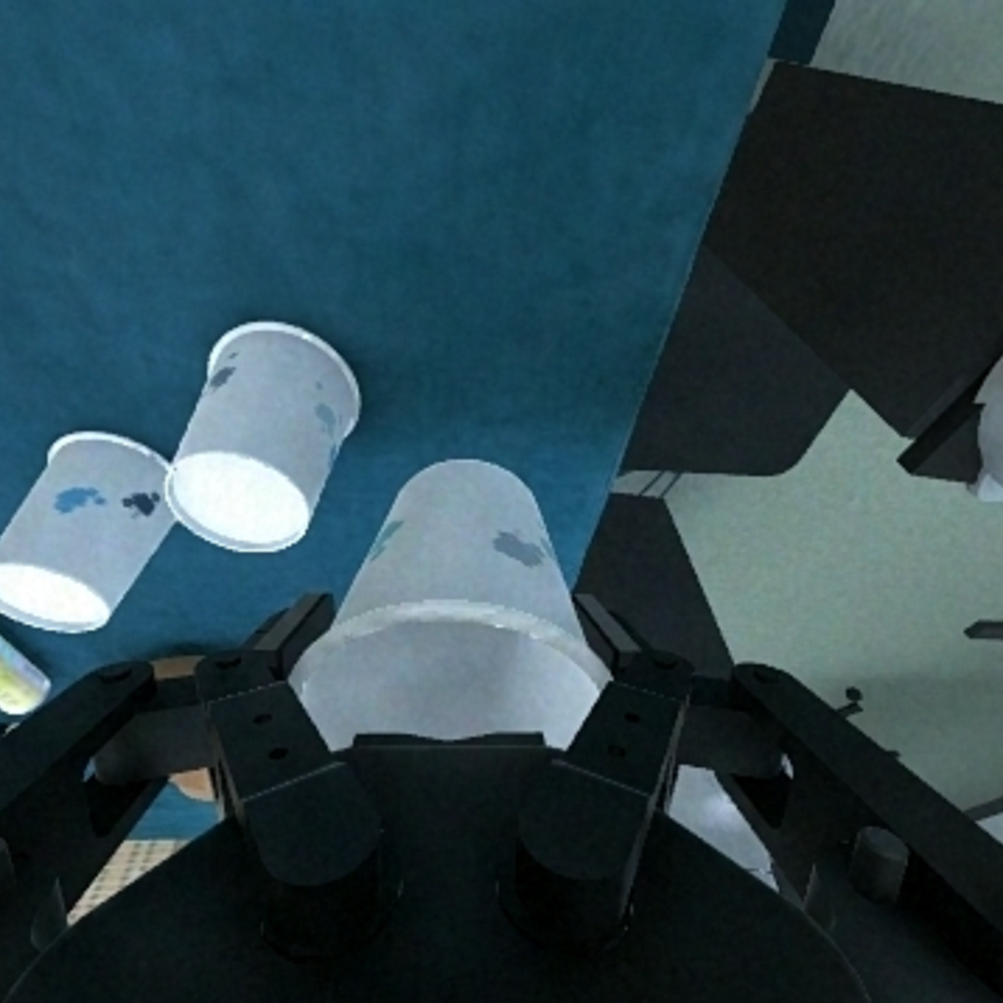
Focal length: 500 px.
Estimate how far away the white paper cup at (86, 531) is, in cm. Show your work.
Real size ≈ 10.5 cm
Edge pixels: (32, 624), (138, 443)
Size in the image = √((138 − 32)² + (624 − 443)²) = 210 px
Depth = focal length × real size / size in the image = 500 × 10.5 / 210 = 25.0 cm
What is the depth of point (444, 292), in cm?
22.5
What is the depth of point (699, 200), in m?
0.202
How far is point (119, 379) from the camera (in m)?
0.250
